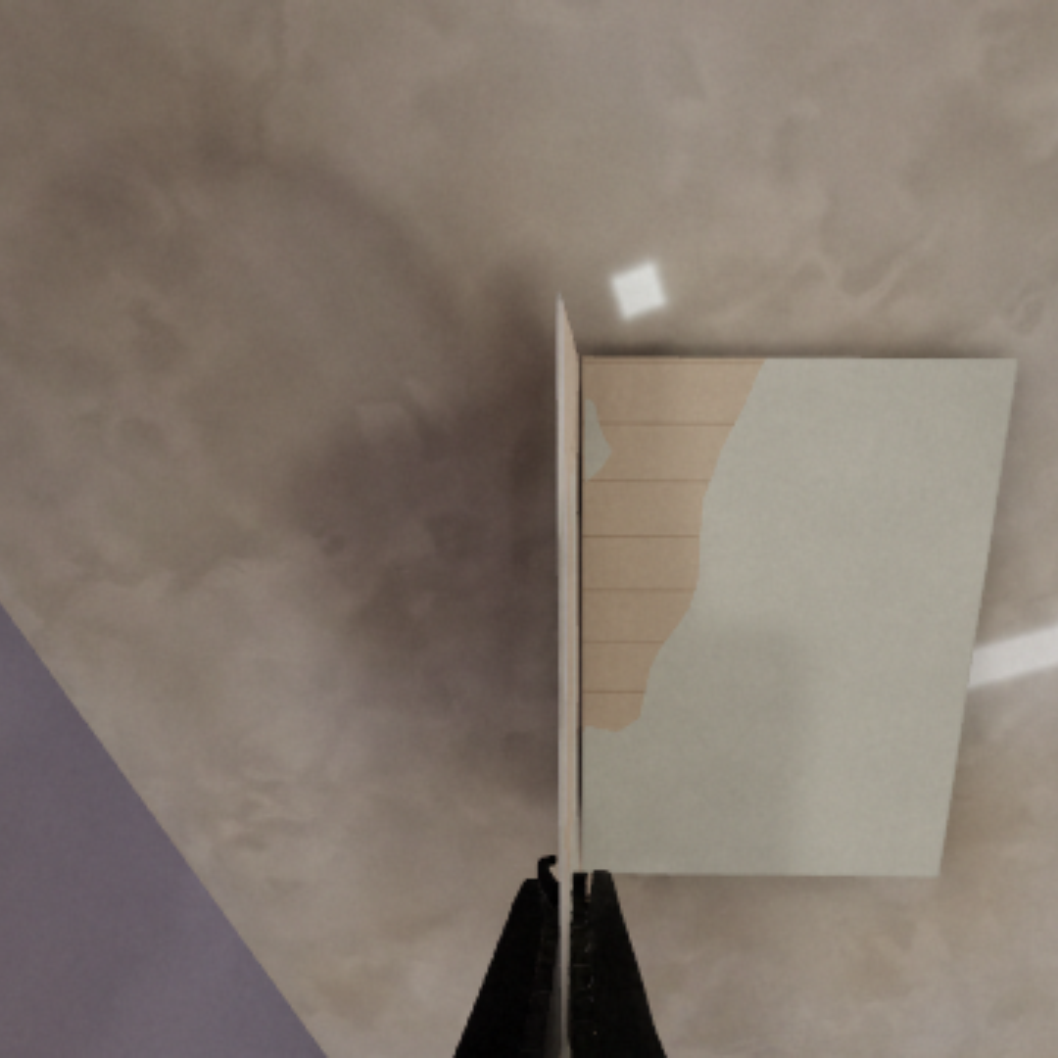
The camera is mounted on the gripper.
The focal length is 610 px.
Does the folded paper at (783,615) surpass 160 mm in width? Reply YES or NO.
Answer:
NO
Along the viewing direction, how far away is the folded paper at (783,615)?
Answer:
144 mm
